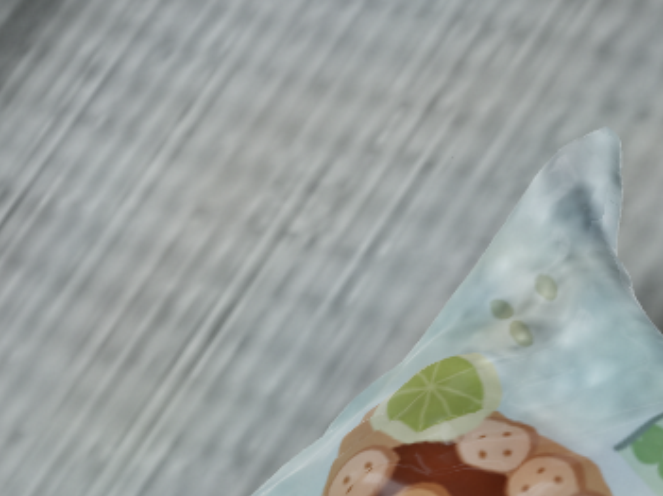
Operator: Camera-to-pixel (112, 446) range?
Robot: Close to 0.632 metres.
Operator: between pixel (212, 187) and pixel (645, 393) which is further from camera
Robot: Farther: pixel (212, 187)
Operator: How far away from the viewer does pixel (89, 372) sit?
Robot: 0.648 metres or so.
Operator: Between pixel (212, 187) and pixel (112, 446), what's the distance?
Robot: 0.061 metres or so.
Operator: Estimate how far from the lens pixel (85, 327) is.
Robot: Approximately 0.656 metres.
